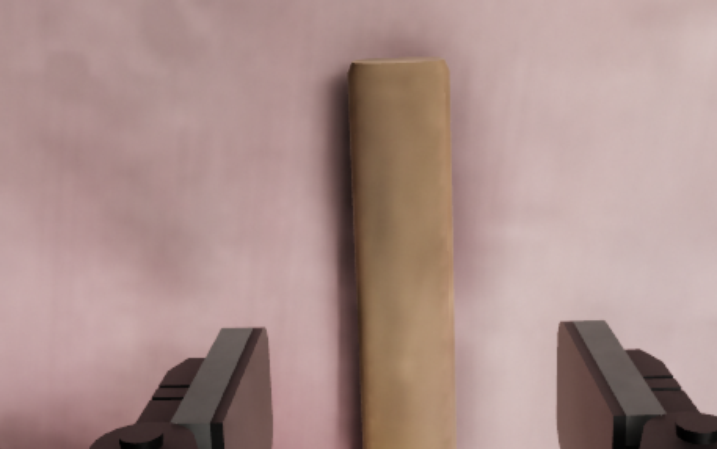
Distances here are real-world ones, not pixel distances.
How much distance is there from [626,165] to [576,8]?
30mm

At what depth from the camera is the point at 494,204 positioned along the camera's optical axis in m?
0.18

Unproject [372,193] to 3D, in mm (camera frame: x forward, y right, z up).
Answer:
(166, 2, 5)

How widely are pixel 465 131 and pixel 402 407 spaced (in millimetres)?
52

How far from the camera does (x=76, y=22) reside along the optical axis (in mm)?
173

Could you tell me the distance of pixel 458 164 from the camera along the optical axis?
6.97 inches

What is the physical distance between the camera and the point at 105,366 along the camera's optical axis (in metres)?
0.19

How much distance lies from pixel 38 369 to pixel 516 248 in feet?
0.32

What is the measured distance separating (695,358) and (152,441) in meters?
0.12

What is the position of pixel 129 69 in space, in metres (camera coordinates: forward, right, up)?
(0.175, -0.042, 0.028)

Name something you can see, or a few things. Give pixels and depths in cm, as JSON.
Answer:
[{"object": "brown wooden stick", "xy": [418, 198], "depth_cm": 16.5}]

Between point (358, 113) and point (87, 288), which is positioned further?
point (87, 288)

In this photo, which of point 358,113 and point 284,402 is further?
point 284,402

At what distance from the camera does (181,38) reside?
0.17m

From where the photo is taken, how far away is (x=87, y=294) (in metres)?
0.19

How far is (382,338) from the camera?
0.17m

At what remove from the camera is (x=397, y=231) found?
16.6 centimetres
